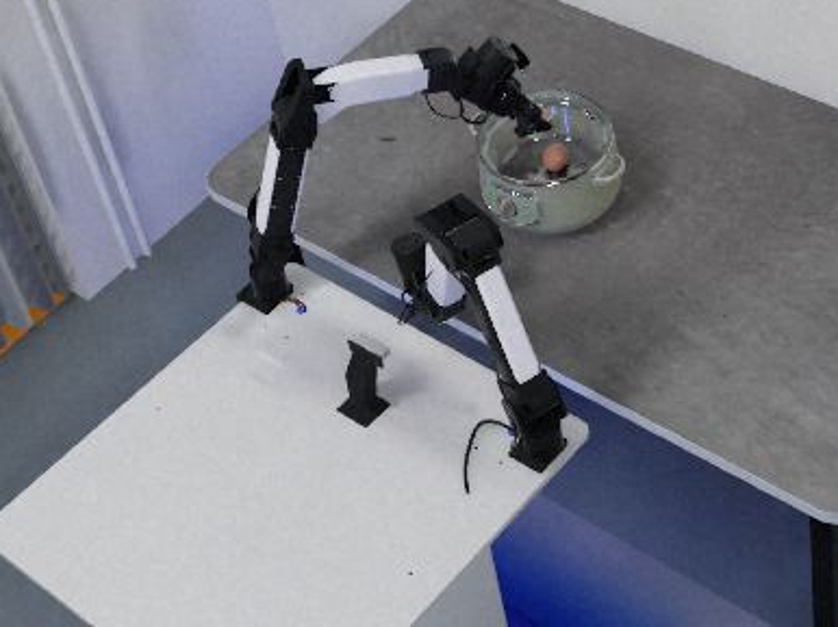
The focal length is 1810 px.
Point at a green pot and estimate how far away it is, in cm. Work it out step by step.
Pixel: (559, 211)
Opposite edges: (485, 201), (620, 175)
Apparent span = sqrt((620 - 485)^2 + (201 - 175)^2) = 137 px
Real span: about 24.1 cm
Distance from the camera = focal length * real span / apparent span = 1810 * 24.1 / 137 = 318.4 cm
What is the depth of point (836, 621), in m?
2.974
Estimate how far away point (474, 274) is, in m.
2.641
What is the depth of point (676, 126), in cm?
330.2
